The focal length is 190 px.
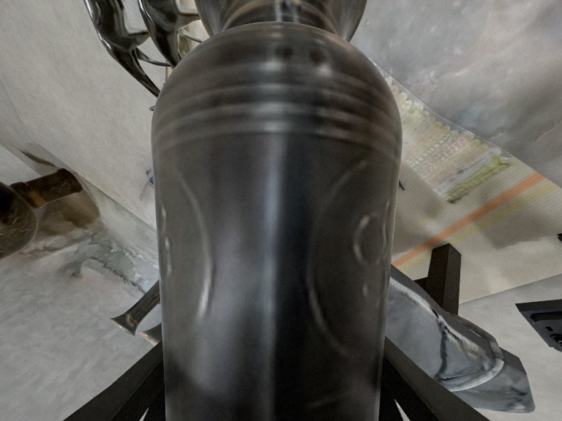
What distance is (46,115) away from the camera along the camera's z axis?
2.326 feet

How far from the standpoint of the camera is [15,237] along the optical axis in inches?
28.80

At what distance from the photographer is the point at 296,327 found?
0.122 feet

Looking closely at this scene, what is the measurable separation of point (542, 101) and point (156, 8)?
48.4 centimetres

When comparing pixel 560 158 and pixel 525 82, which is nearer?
pixel 525 82

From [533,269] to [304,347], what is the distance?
0.550 meters

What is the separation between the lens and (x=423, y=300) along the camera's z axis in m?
0.190

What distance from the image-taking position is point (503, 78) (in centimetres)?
23.5

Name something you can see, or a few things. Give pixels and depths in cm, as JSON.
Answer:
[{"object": "black metal deer figurine", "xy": [125, 39], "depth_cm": 27.1}, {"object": "dark brown vase", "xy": [22, 212], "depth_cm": 74.8}]

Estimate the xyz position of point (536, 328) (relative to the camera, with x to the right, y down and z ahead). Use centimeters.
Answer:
(35.0, 16.2, 25.5)

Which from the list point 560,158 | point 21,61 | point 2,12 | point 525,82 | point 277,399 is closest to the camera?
point 277,399

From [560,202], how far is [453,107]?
21.4 cm

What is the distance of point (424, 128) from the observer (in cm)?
29.0

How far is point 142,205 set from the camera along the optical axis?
2.626 feet

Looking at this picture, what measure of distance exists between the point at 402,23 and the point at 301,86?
33.9 centimetres

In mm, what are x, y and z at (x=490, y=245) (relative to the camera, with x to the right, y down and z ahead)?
(389, 66, 344)

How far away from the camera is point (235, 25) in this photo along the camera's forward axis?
6.6 centimetres

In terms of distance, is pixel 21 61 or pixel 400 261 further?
pixel 21 61
